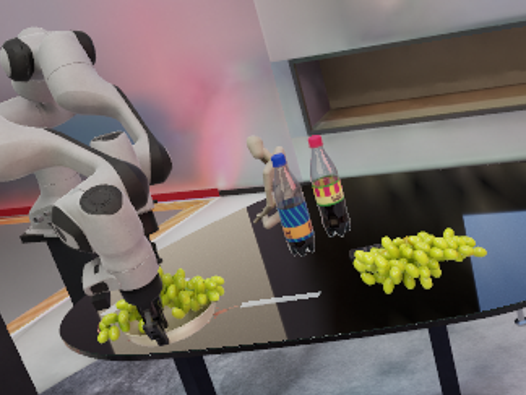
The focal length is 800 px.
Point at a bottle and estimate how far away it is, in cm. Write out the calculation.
Position in the image: (323, 163)
Endpoints: (316, 144), (339, 235)
Size in the image = √((339 − 316)² + (235 − 144)²) = 94 px
Real size ≈ 21.4 cm
Depth = focal length × real size ÷ size in the image = 800 × 21.4 ÷ 94 = 182.1 cm
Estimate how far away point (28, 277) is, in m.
3.124
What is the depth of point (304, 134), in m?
3.187
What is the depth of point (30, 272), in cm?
316.8
